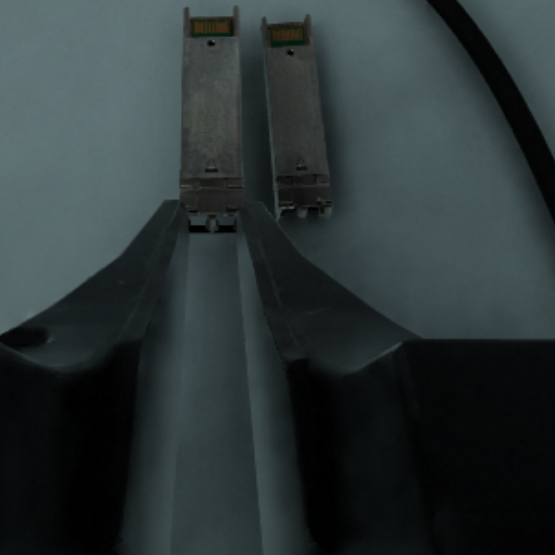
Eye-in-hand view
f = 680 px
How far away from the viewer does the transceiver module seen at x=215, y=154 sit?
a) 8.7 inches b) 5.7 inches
b
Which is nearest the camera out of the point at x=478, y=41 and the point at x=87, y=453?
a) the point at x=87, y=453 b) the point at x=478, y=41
a
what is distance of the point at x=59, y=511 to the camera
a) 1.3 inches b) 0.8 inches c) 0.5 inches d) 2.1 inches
d
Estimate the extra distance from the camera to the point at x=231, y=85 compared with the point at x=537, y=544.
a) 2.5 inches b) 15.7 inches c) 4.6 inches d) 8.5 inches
c
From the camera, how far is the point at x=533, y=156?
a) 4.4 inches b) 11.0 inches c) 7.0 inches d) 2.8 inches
c
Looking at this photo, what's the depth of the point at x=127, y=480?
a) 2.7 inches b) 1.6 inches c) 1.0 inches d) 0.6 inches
a
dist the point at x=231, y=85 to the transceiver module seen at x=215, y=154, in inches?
0.7 inches
